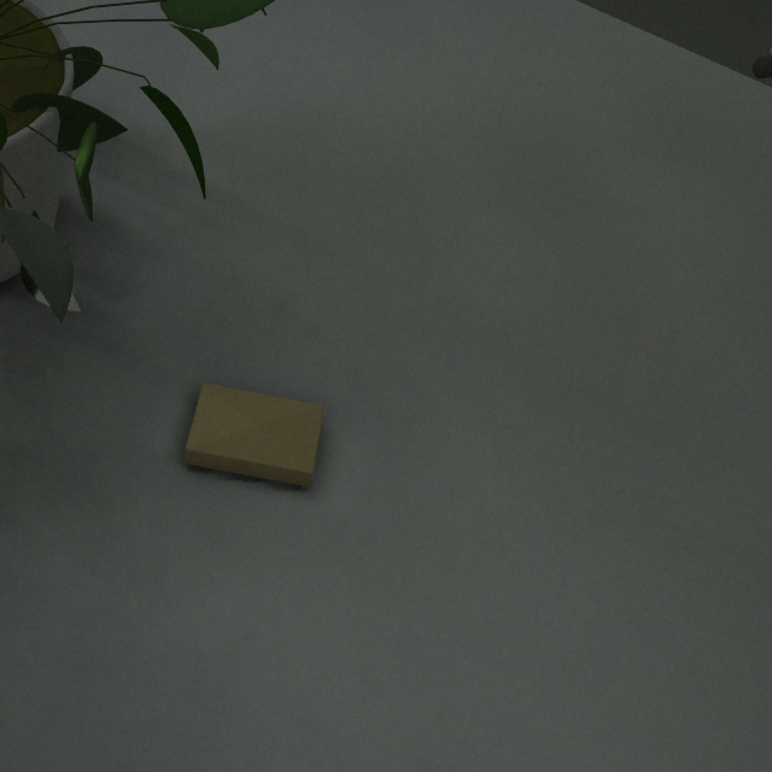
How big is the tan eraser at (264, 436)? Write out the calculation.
True size: about 7.5 cm
Edge pixels: (191, 422), (316, 446)
Size in the image = sqrt((316 - 191)^2 + (446 - 422)^2) = 127 px
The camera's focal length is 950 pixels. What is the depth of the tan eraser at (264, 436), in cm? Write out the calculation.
Distance from the camera = focal length * true size / size in the image = 950 * 7.5 / 127 = 56.1 cm
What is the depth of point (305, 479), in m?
0.564
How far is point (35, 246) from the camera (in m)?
0.445
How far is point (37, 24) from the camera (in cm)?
58.2
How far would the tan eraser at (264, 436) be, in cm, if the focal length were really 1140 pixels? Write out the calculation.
Distance from the camera = focal length * true size / size in the image = 1140 * 7.5 / 127 = 67.3 cm
